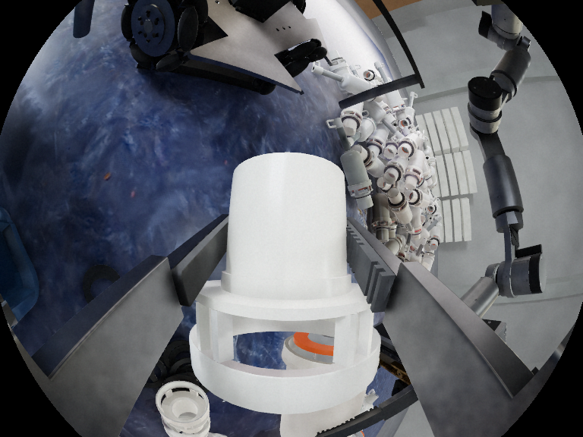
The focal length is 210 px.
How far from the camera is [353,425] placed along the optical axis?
0.317 ft

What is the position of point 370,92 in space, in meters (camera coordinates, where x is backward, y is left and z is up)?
(-0.337, -0.155, 0.246)

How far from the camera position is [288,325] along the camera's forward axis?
0.119m

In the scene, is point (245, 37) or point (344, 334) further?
point (245, 37)

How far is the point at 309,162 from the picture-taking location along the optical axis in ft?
0.237

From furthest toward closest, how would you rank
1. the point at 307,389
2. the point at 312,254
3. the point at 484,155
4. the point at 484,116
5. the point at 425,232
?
the point at 425,232
the point at 484,155
the point at 484,116
the point at 312,254
the point at 307,389

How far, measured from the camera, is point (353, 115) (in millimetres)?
650

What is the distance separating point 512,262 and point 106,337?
36.7cm

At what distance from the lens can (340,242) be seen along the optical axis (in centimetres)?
7.5

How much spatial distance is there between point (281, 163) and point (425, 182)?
3.395 ft

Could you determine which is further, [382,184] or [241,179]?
[382,184]

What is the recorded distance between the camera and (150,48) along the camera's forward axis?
7.39 inches

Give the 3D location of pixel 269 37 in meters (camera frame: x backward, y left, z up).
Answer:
(-0.255, 0.037, 0.302)

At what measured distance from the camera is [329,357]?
139 mm

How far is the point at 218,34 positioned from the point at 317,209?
0.514m

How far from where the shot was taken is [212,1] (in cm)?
17.5

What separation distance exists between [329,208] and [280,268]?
0.027m
